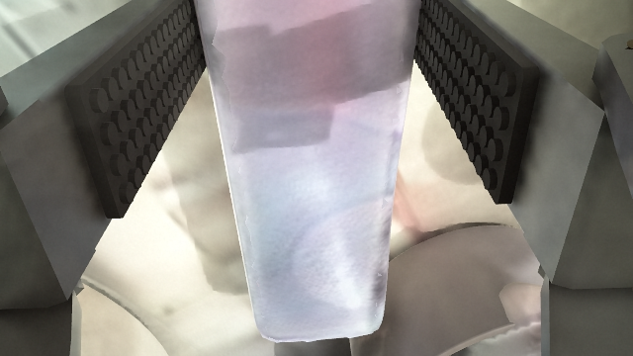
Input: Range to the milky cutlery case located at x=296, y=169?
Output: 0.135 meters
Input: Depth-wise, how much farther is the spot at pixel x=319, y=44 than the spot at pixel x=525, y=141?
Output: 0.048 meters
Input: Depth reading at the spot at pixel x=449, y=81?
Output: 0.086 meters
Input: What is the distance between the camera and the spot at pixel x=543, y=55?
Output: 0.058 meters
